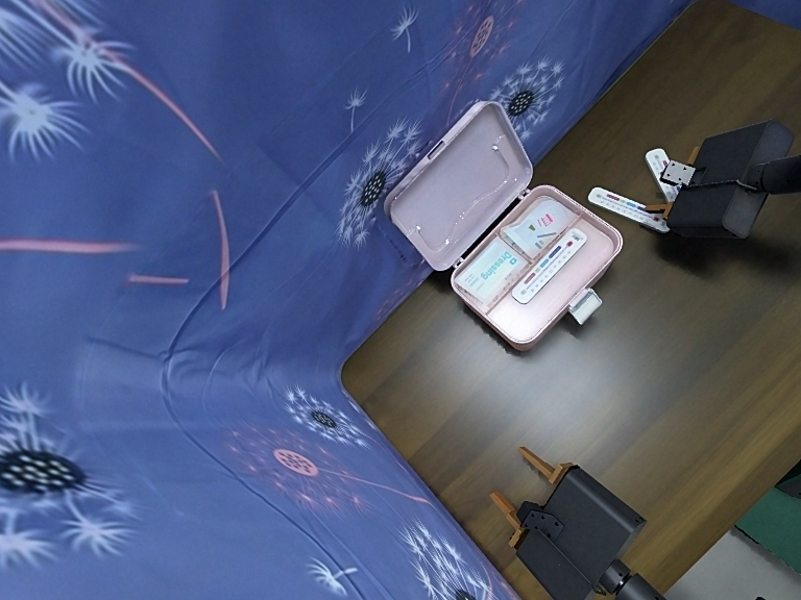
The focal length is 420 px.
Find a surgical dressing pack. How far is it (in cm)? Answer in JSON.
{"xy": [487, 285], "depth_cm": 66.4}
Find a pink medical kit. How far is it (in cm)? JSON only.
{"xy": [469, 154], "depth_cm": 63.2}
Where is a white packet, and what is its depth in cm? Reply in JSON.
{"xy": [535, 239], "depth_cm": 66.4}
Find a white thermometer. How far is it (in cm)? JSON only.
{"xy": [637, 209], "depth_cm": 73.7}
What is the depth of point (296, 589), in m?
0.243
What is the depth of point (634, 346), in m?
0.695
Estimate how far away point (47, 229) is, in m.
0.269
